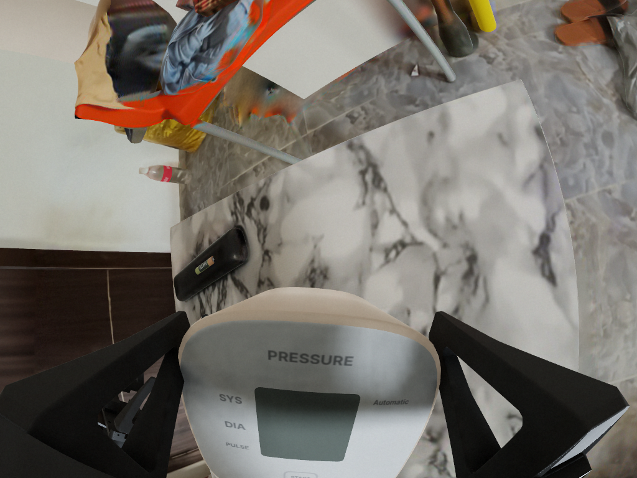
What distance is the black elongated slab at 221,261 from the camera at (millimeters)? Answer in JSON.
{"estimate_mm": 301}
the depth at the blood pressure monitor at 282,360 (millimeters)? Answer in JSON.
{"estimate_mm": 91}
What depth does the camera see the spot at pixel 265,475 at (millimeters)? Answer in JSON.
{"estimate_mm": 118}
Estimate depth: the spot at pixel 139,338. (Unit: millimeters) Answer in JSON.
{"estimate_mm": 74}
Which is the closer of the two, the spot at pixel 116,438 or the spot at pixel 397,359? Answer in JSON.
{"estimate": "spot at pixel 397,359"}
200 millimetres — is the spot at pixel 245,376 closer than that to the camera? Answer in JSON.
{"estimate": true}
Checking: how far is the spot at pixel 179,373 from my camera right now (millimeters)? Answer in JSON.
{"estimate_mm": 93}
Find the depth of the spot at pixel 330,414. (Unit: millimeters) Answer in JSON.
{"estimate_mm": 99}
